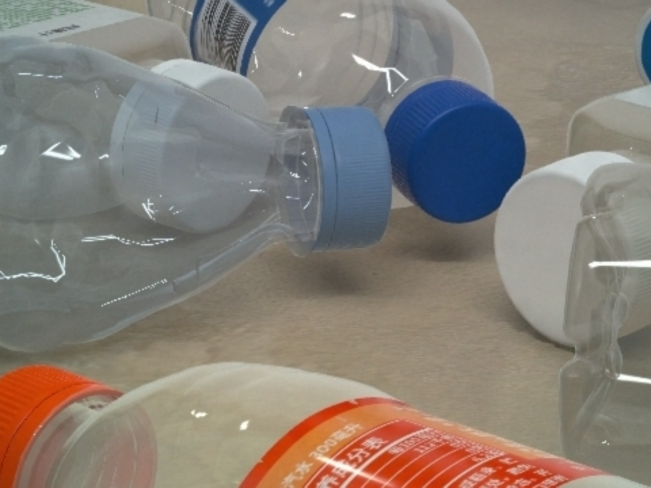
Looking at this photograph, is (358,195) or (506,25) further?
(506,25)

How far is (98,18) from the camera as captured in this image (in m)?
0.576

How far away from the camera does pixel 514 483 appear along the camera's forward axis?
291 millimetres

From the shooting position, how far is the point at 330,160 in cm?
48.2

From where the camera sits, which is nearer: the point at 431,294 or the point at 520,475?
the point at 520,475

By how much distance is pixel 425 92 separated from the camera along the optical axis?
1.692ft

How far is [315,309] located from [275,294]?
12mm

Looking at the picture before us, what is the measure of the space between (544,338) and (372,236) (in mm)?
43

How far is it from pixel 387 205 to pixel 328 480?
0.191 m

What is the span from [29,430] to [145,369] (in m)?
0.117

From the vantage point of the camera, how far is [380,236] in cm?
49.3

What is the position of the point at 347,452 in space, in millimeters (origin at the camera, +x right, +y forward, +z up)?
(3, 304, -28)

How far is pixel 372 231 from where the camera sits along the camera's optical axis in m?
0.490

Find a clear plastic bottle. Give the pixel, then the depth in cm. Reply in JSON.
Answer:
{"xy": [143, 193], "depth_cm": 45.8}

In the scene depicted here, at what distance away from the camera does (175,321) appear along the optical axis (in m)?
0.492

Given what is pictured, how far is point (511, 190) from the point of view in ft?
1.566

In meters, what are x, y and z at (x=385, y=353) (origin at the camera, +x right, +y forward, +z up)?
(0.013, 0.477, -0.023)
